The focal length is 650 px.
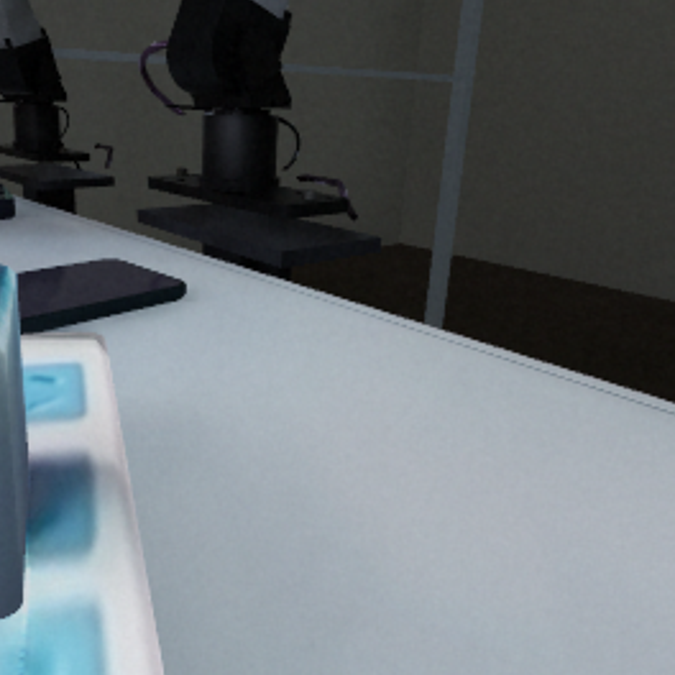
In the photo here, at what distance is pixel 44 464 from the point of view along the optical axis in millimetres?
117

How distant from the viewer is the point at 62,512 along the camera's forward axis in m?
0.105

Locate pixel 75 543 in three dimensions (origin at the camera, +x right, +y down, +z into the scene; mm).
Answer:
(-41, 32, 98)

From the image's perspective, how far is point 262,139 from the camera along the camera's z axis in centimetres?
50.2

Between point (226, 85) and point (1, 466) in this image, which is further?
point (226, 85)

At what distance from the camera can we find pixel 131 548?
10.1cm

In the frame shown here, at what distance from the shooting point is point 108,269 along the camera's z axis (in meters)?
0.344

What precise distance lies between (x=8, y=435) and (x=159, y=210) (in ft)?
1.775

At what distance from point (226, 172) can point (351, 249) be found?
0.380 ft

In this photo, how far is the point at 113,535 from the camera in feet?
0.332

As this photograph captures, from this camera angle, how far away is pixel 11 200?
19.75 inches

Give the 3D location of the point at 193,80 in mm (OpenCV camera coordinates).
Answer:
(-113, -200, 481)

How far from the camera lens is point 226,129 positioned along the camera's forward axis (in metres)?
0.491

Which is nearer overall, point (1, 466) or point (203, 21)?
point (1, 466)

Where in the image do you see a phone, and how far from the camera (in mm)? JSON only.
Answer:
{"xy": [65, 292], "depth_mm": 298}

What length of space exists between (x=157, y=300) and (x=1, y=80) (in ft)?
2.116

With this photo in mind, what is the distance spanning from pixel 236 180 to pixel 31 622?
0.453 meters
